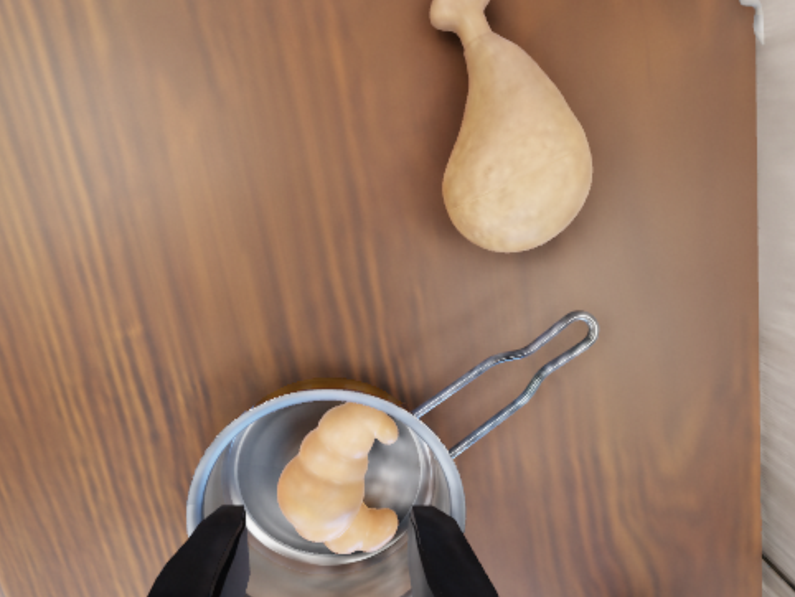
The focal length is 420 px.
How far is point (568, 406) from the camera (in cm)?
17.7
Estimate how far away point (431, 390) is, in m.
0.17
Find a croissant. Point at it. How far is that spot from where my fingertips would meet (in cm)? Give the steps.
Where the fingertips would meet: pixel (329, 538), depth ≈ 13.5 cm
Croissant: pixel (320, 484), depth ≈ 15.0 cm
Ahead = object depth - fingertip depth = 15.0 - 13.5 = 1.5 cm
Right of the fingertips ≈ -0.4 cm
Down from the fingertips ≈ -1.1 cm
Straight-line distance = √(ahead² + right² + down²) = √(1.5² + (-0.4)² + (-1.1)²) = 1.9 cm
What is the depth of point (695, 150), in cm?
16.0
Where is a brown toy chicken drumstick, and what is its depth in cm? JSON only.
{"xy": [508, 154], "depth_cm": 12.2}
